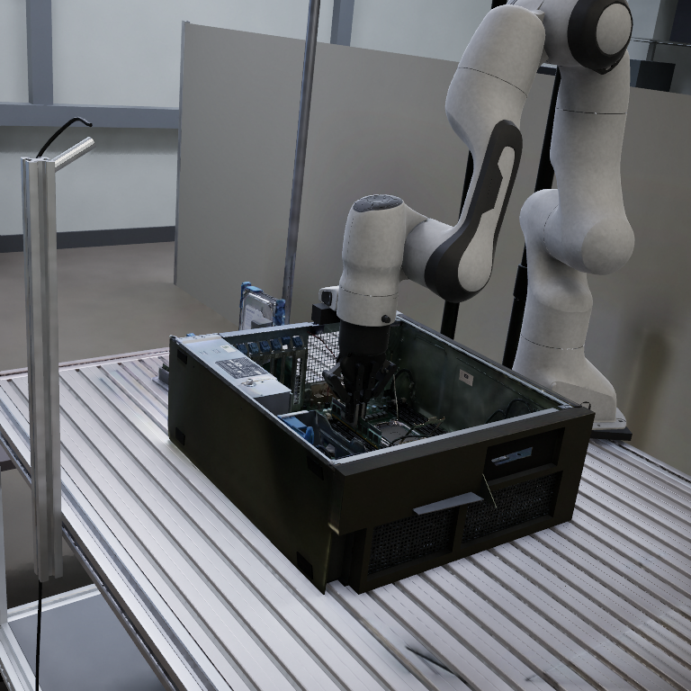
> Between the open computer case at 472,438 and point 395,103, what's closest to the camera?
open computer case at 472,438
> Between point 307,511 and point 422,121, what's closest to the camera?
point 307,511
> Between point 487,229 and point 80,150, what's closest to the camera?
point 80,150
